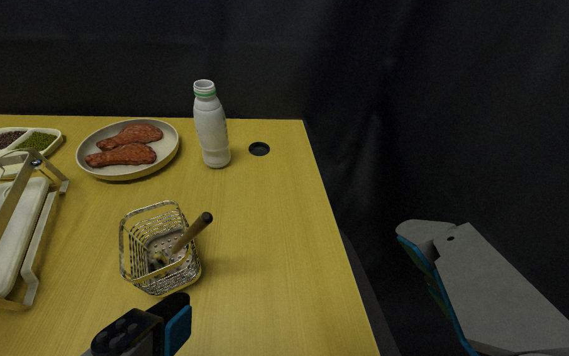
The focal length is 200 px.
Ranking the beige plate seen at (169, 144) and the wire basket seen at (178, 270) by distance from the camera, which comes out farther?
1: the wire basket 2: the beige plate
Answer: 2
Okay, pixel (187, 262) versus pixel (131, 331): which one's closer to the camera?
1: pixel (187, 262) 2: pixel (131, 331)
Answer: 2
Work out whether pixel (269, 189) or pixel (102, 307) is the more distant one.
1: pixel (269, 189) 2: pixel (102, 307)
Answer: 1
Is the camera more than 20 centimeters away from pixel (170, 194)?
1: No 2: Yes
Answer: 2
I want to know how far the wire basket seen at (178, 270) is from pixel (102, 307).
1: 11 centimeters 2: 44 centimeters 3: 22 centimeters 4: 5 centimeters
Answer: 1
